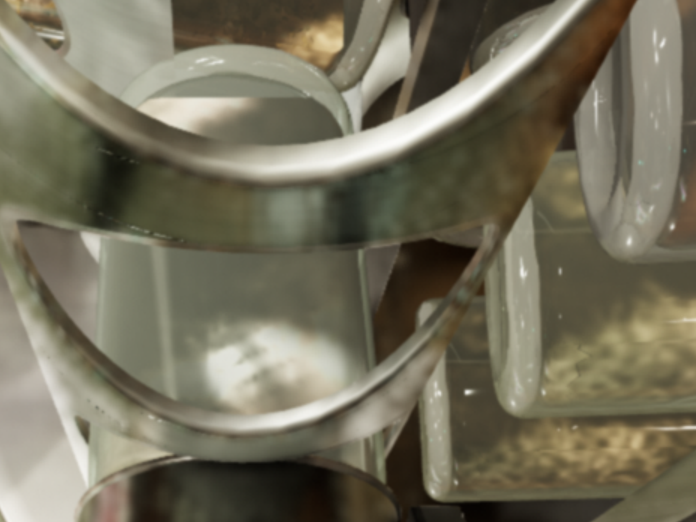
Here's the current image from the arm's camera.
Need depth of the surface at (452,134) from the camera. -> The camera is 0.07 m from the surface at (452,134).
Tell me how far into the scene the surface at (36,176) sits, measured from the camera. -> The camera is 0.08 m from the surface at (36,176).
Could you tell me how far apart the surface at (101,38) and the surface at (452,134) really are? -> Approximately 0.12 m.
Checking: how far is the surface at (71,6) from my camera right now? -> It's 0.18 m away.
